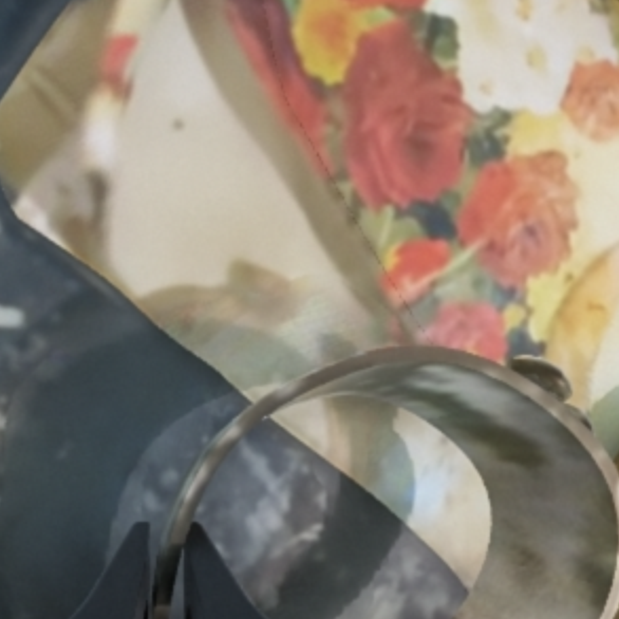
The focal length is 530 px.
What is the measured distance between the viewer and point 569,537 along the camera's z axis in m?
0.128

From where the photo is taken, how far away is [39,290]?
12.2 cm

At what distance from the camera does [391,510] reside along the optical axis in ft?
0.501

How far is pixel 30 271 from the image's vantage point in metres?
0.122

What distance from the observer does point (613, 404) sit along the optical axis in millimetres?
191

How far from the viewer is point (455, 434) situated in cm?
14.2

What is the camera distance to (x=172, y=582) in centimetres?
8.2

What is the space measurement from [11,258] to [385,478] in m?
0.116

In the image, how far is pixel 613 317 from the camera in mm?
195

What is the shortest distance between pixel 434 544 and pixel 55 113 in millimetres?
154

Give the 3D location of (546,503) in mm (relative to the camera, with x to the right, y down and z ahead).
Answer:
(52, 47, 133)

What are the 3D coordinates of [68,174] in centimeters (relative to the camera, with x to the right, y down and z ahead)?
(-6.0, -3.2, 13.0)

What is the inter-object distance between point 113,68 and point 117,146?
0.063ft

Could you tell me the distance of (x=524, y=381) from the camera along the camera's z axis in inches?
4.72

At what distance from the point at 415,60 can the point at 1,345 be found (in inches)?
5.42

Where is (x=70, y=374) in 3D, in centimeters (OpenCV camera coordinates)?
(-6.0, 1.6, 12.1)

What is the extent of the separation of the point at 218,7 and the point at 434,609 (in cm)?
17.6
